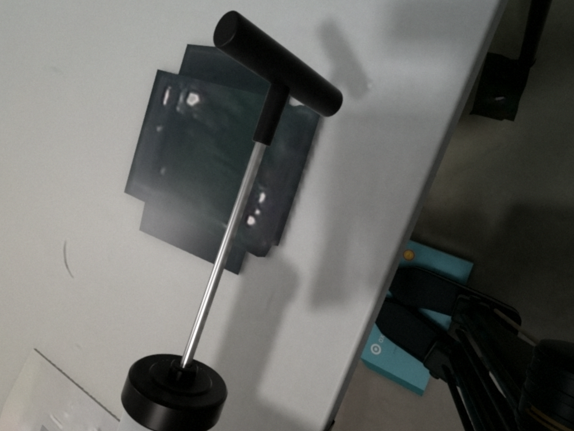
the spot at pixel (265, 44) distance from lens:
0.146 metres
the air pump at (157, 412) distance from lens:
0.149 metres
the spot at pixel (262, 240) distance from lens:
0.266 metres
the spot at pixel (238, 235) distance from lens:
0.275 metres
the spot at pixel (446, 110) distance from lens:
0.222 metres
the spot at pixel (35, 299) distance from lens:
0.374 metres
